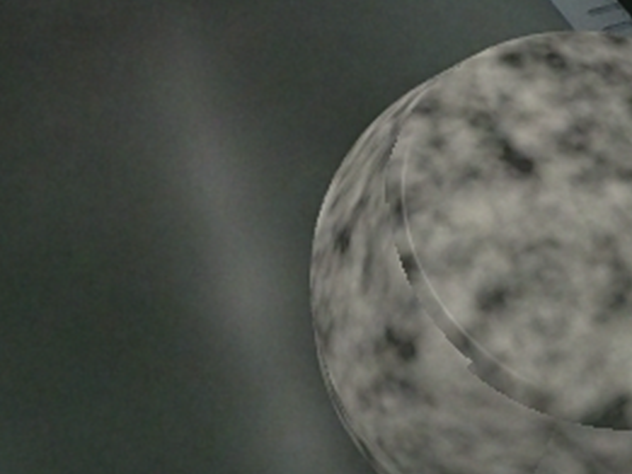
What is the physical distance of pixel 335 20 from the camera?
24.6cm

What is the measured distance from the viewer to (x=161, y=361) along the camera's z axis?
0.634 feet

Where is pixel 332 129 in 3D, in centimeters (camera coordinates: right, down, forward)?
(0.5, -3.6, 22.2)

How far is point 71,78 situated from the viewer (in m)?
0.25

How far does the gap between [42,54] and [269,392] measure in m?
0.18

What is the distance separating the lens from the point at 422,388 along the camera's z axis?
0.413 ft

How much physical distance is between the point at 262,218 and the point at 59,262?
0.07 m

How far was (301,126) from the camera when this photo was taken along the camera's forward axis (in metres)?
0.22

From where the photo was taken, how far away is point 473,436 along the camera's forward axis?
0.12m

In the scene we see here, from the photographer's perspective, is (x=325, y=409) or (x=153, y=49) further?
(x=153, y=49)

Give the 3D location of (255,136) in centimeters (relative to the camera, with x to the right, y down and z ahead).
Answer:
(-2.1, -3.4, 22.5)

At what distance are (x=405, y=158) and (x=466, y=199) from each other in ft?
0.05

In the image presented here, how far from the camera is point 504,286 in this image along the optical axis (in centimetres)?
11.9

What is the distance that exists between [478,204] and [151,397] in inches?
4.54

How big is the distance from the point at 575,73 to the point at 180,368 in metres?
0.14

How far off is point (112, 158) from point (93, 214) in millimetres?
22

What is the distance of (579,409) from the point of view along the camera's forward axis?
10.7 centimetres

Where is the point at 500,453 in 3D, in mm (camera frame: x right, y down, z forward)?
(34, 42, 119)

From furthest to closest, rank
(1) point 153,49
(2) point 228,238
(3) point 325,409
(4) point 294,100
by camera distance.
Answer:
(1) point 153,49
(4) point 294,100
(2) point 228,238
(3) point 325,409

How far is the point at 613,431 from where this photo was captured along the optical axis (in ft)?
0.35

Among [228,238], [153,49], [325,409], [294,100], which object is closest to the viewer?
[325,409]

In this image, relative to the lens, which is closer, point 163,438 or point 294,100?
point 163,438
